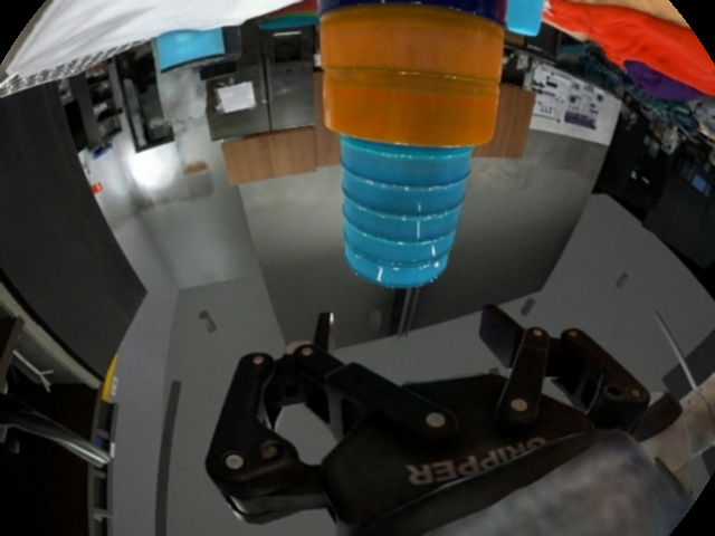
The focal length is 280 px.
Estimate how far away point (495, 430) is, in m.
0.062
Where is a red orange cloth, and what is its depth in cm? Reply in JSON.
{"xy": [552, 12], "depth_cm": 31.2}
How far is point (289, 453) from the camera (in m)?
0.058
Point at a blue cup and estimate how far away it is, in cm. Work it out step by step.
Position in the image: (400, 277)
Edge pixels: (344, 255), (441, 273)
Size in pixels = sqrt((441 - 344)^2 + (273 - 255)^2) = 99 px
True size ≈ 6.4 cm
Depth = focal length * true size / size in pixels = 280 * 6.4 / 99 = 18.1 cm
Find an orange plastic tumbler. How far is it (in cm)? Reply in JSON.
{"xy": [447, 125], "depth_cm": 9.5}
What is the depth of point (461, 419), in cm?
6.9
